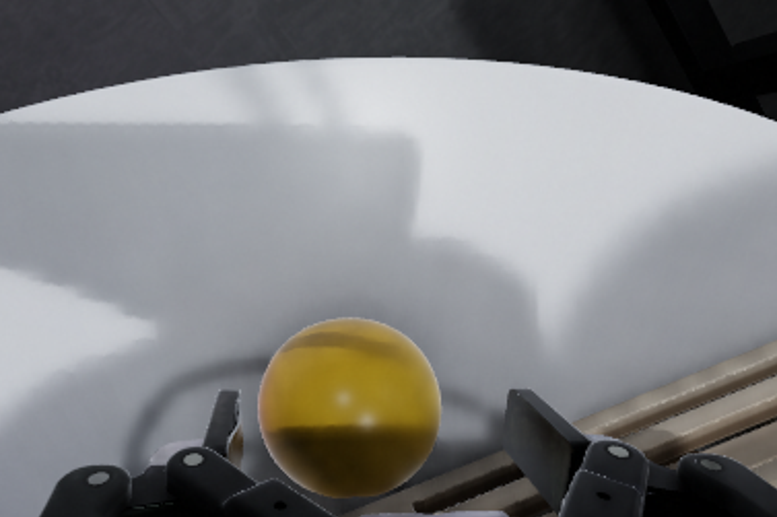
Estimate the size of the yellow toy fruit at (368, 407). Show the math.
Real span ≈ 5.8 cm
Opposite edges: (257, 407), (441, 407)
Apparent span = 441 - 257 = 184 px
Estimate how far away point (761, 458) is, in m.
0.161
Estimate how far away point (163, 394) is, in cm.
18.7
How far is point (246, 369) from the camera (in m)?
0.188
